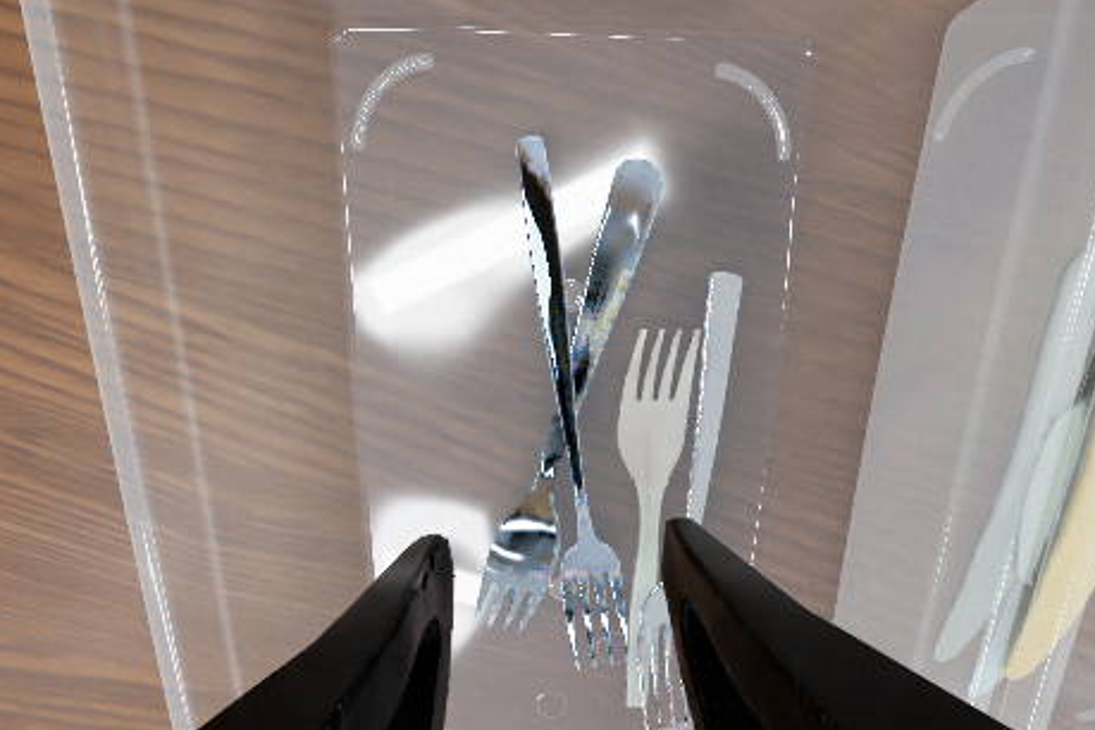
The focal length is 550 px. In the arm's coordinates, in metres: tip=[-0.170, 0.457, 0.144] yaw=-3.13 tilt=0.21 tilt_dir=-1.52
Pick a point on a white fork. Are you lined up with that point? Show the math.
White fork: at (645, 432)
Where the gripper would land: (546, 401)
Offset right in the image ≈ 0.037 m
Offset up in the image ≈ -0.014 m
Image right, in the arm's axes = (cos(yaw), sin(yaw)) = (cos(-3.13), sin(-3.13)) = (-1.000, -0.012)
Image up, in the arm's axes = (-sin(yaw), cos(yaw)) = (0.012, -1.000)
Move = offset right × image right + offset up × image up = 0.037 × (-1.000, -0.012) + (-0.014) × (0.012, -1.000) = (-0.037, 0.014) m
Target = tip + move = (-0.170, 0.457) + (-0.037, 0.014) = (-0.207, 0.471) m
Distance to move = √((-0.037)² + 0.014²) = 0.040 m
Lined up (within 0.02 m)? 0.040 ≥ 0.02, so no
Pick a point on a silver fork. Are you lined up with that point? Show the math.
Silver fork: at (554, 280)
Where the gripper would land: (546, 401)
Offset right in the image ≈ 0.006 m
Offset up in the image ≈ 0.044 m
Image right, in the arm's axes = (cos(yaw), sin(yaw)) = (cos(-3.13), sin(-3.13)) = (-1.000, -0.012)
Image up, in the arm's axes = (-sin(yaw), cos(yaw)) = (0.012, -1.000)
Move = offset right × image right + offset up × image up = 0.006 × (-1.000, -0.012) + 0.044 × (0.012, -1.000) = (-0.005, -0.044) m
Target = tip + move = (-0.170, 0.457) + (-0.005, -0.044) = (-0.175, 0.413) m
Distance to move = √((-0.005)² + (-0.044)²) = 0.044 m
Lined up (within 0.02 m)? 0.044 ≥ 0.02, so no
